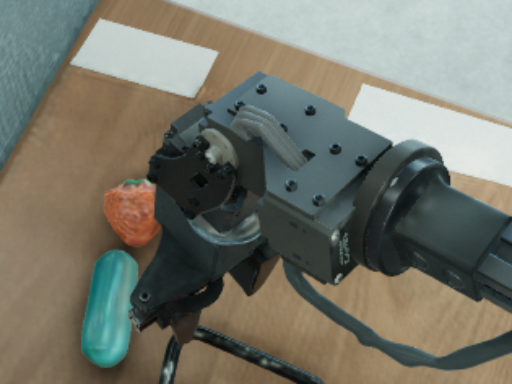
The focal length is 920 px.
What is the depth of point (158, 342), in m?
0.568
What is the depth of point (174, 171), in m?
0.388
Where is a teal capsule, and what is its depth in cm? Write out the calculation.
Pixel: (109, 303)
Edges: (100, 365), (119, 250)
Size in the image = √((119 - 100)² + (365 - 250)²) = 117 px
Physical size ≈ 7.0 cm
Distance from the camera = focal length · physical size / size in the image = 920 · 7.0 / 117 = 55.0 cm
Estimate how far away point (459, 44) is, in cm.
147.2
